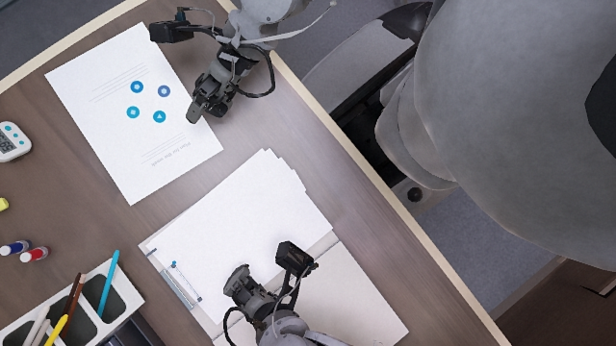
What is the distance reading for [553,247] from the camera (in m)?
0.32

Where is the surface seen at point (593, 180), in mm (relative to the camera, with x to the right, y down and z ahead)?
(182, 5, 248)

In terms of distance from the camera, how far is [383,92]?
2.472ft

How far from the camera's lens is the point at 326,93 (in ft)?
3.92

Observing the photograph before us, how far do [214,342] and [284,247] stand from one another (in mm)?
281

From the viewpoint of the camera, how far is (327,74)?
3.951ft

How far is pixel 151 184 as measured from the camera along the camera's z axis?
0.76 m

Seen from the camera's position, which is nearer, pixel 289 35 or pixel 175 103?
pixel 289 35

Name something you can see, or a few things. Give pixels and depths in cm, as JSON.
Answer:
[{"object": "printed paper sheet", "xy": [123, 77], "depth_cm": 75.8}, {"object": "yellow pen", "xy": [50, 338], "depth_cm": 57.4}, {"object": "white pen", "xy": [39, 317], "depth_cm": 56.7}, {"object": "light blue pencil", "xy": [115, 260], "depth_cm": 67.2}]

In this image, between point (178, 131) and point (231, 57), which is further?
point (178, 131)

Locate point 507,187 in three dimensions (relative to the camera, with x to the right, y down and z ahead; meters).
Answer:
(0.152, 0.011, 0.296)

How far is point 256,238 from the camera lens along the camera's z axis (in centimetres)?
78.0

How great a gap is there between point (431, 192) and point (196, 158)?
76.1 centimetres

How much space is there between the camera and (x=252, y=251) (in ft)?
2.55

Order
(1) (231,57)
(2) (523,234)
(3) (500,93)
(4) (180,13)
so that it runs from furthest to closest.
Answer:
(4) (180,13)
(1) (231,57)
(2) (523,234)
(3) (500,93)

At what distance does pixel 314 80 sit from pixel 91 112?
0.66m

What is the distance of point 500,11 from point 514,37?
0.02 m

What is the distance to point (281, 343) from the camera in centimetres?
51.2
